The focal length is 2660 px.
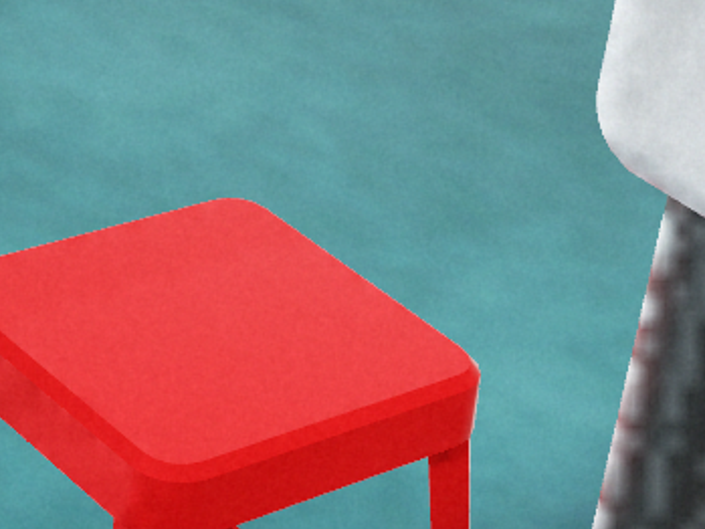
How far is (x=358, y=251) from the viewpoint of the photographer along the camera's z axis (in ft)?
9.08

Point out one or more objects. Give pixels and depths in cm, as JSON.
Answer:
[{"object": "stool", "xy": [132, 344], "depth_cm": 170.1}]

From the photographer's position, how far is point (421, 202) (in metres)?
2.88

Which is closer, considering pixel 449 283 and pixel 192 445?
pixel 192 445

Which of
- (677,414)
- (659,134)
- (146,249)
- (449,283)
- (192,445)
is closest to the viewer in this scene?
(659,134)

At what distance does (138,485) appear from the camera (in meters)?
1.59

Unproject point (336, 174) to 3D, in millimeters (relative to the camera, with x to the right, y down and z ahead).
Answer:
(-18, -98, 2911)

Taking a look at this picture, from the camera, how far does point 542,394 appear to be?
2.57m

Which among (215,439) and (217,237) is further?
(217,237)

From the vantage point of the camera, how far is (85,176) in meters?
2.83

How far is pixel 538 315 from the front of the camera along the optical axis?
8.862 feet

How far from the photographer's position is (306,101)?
3.06 meters

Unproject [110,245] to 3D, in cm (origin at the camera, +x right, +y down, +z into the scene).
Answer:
(-16.5, -1.3, 180.8)

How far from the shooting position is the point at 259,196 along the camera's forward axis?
9.320 feet

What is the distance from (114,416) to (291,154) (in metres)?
1.33

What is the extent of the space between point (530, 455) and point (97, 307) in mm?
822

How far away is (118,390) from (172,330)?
3.37 inches

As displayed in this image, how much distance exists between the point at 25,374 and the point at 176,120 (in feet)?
4.35
